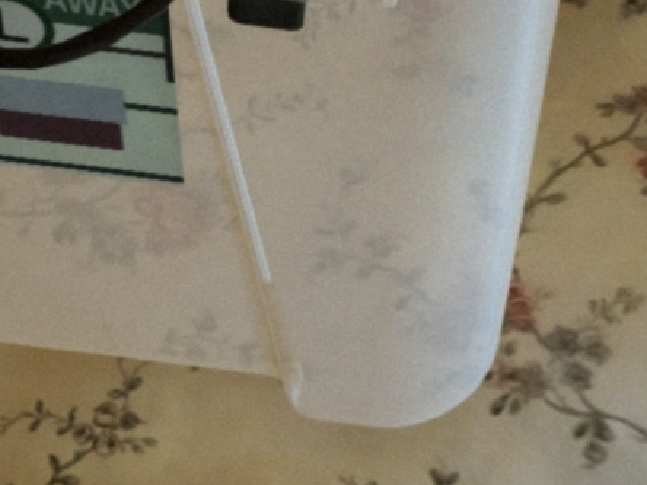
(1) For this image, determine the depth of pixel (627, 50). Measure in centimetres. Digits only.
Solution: 146
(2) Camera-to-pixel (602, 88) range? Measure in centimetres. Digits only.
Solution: 145
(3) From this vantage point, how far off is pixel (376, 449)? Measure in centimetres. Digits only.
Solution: 135
